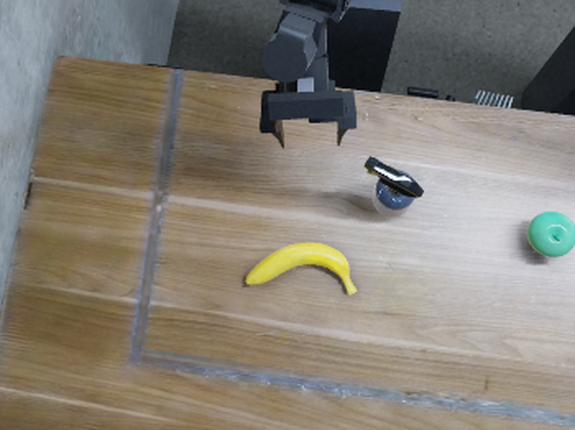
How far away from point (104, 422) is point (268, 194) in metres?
0.445

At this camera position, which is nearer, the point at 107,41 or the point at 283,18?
the point at 283,18

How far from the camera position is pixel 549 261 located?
1560 mm

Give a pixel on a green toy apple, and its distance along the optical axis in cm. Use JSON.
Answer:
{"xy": [546, 240], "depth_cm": 149.1}

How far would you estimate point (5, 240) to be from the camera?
1.540 meters

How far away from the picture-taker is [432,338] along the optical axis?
154.7 centimetres

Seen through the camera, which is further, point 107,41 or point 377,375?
point 107,41

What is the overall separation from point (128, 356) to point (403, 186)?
516 millimetres

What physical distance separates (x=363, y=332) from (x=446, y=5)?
1.249 metres

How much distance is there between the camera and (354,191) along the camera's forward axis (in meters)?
1.583

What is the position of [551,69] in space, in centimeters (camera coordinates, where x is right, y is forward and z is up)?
(57.1, 217.0, 31.7)

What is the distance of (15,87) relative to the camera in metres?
1.472

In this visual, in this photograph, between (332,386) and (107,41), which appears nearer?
(332,386)

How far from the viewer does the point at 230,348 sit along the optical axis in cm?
155.2

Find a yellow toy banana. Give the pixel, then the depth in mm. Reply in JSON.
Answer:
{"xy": [324, 255], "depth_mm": 1537}

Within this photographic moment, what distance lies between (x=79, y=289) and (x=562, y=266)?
2.491 ft

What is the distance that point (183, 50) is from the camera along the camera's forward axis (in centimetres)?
253.1

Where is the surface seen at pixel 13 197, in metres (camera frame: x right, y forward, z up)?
(-0.439, 1.545, 0.027)

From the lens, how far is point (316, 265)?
1.568 metres
